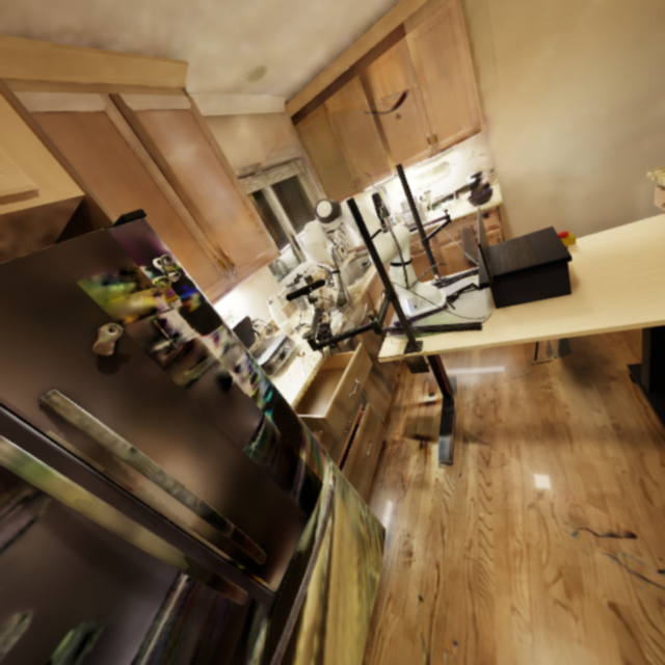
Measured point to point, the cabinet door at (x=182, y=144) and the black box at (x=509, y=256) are 1.575 m apart.
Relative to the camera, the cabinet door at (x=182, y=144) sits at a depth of 1.293 m.
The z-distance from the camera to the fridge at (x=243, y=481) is 0.774 m.
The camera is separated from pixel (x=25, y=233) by 0.771 m.
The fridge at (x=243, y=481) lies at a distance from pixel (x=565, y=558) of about 1.310 m.
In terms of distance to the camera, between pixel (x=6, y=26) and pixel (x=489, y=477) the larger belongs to pixel (x=489, y=477).
